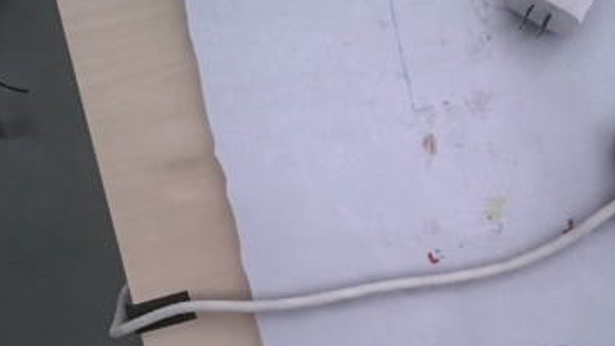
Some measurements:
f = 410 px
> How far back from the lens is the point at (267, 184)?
28.3 cm
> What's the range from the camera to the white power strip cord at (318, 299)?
27.1 cm
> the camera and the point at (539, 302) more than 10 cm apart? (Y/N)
Y
